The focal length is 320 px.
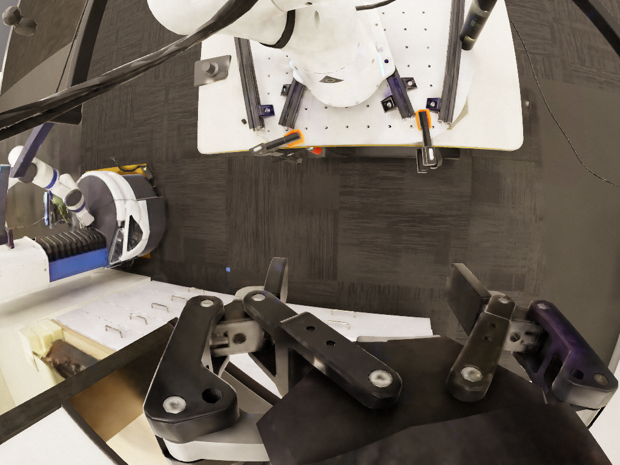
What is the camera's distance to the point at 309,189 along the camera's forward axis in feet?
4.88

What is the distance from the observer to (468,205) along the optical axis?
1280mm

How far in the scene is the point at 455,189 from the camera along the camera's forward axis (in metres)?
1.29

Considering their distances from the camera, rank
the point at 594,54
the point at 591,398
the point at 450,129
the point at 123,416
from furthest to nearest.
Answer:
1. the point at 594,54
2. the point at 123,416
3. the point at 450,129
4. the point at 591,398

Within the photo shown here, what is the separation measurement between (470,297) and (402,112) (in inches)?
18.64

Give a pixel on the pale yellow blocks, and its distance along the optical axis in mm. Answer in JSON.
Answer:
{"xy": [54, 328], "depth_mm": 973}

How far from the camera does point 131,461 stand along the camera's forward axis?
3.420 feet

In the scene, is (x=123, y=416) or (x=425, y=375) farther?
(x=123, y=416)

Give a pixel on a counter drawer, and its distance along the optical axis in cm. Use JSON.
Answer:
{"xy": [87, 325], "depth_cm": 106.5}

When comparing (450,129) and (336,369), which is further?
(450,129)

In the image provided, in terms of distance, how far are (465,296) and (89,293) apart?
1.91 meters

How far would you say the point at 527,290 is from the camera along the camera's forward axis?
124.0 cm

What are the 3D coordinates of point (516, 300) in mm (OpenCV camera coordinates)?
(974, 319, 1264)

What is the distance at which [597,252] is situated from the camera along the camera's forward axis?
1.10 meters

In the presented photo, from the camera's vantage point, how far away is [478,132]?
1.717ft

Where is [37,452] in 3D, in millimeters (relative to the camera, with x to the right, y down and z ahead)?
(-415, 335, 271)

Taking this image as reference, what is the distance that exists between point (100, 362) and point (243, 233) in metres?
1.16

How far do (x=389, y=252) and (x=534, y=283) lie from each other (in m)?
0.73

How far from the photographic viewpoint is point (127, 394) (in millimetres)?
610
